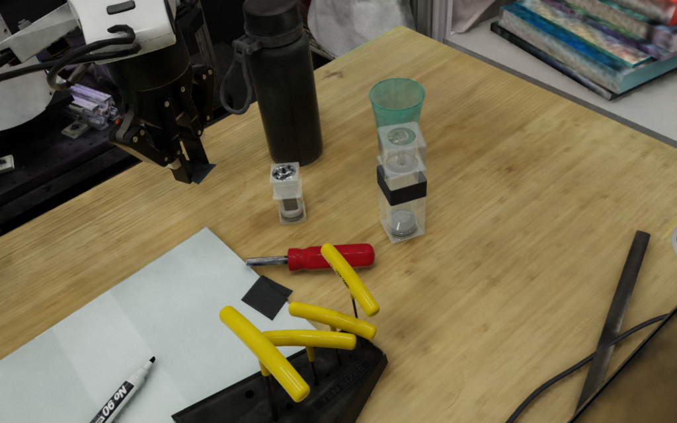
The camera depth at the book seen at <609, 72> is 92.1 centimeters.
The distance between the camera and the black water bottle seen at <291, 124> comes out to 75.6 centimeters.
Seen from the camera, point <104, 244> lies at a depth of 74.1 centimeters.
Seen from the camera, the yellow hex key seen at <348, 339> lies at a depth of 46.6 centimeters.
